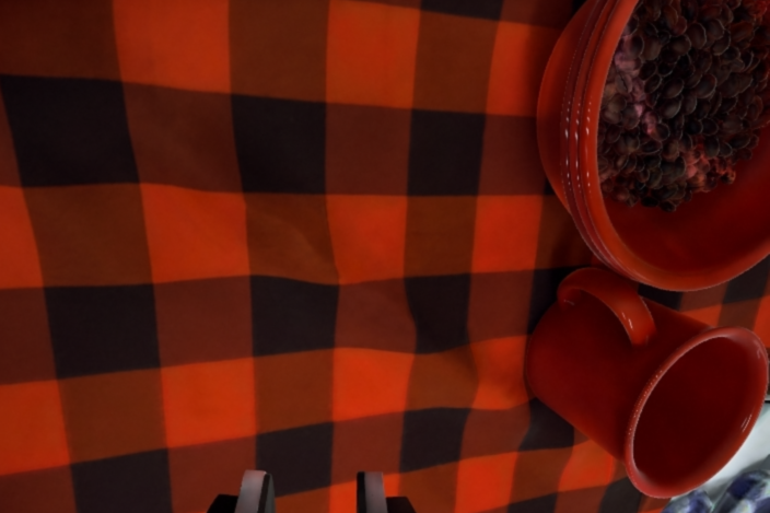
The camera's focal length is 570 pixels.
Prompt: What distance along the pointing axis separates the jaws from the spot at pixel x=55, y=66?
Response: 9.7 cm.

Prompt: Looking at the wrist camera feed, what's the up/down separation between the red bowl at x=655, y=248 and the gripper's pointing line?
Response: 1.0 cm up.

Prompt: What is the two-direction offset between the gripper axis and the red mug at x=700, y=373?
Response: 20.1 cm right; 6.4 cm down.

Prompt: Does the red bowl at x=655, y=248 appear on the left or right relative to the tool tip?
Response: Right.

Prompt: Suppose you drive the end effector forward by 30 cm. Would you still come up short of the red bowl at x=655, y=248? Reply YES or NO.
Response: NO.

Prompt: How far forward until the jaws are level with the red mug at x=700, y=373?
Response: 15.4 cm.

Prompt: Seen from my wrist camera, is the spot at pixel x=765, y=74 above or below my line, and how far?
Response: 9.0 cm up.

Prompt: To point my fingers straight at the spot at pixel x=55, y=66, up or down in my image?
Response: Up.

